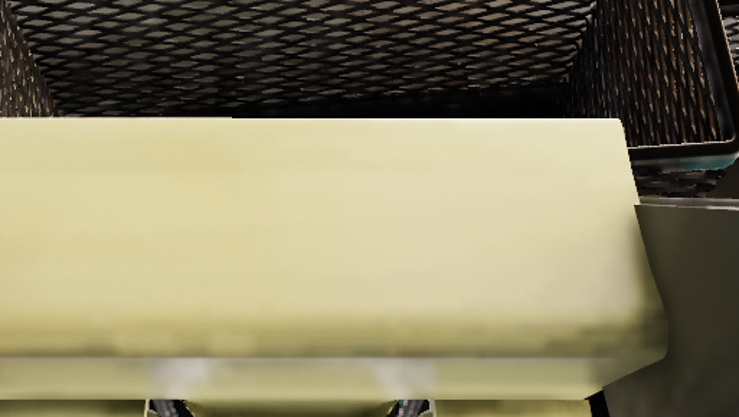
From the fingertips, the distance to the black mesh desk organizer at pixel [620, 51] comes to 12.7 cm.
